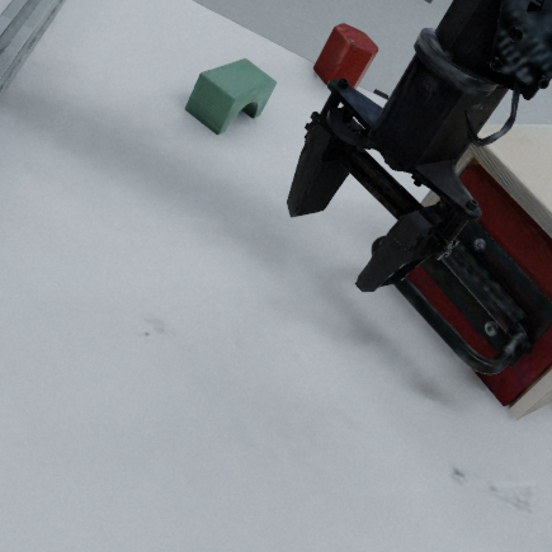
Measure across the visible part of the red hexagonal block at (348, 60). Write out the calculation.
Physical size ≈ 4.1 cm
Edges: (323, 47), (366, 69)
Size in the image = √((366 - 323)² + (69 - 47)²) = 48 px
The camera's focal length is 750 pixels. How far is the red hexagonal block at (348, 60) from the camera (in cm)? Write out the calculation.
Distance = focal length × physical size / size in the image = 750 × 4.1 / 48 = 64.1 cm
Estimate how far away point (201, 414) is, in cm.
33.9
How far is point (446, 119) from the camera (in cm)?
32.7
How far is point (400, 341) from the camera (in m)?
0.444
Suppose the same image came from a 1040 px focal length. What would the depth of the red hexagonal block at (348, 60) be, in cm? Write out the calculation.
Distance = focal length × physical size / size in the image = 1040 × 4.1 / 48 = 88.8 cm
